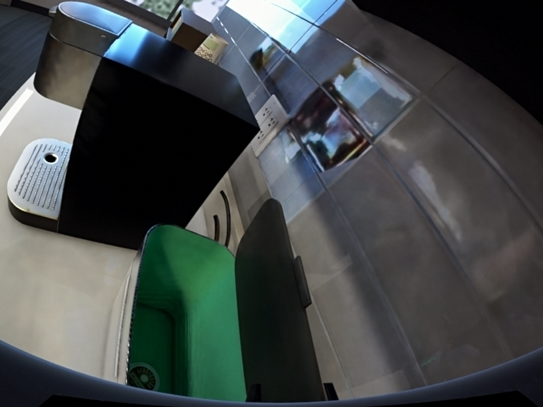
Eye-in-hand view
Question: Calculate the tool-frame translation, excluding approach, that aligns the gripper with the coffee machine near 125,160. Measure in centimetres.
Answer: 21.7 to the left, 21.6 up

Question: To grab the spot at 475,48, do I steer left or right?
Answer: right

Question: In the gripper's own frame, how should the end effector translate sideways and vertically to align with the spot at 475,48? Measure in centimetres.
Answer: 22.4 to the right, 33.2 up

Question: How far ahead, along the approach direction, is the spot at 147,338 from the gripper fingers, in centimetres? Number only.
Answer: 21.7

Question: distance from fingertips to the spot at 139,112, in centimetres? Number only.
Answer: 32.6

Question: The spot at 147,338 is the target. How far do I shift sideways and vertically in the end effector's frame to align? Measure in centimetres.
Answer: 22.4 to the left, 5.0 down

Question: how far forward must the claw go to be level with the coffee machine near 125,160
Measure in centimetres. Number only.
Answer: 13.7

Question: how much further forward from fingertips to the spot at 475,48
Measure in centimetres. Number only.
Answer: 3.0

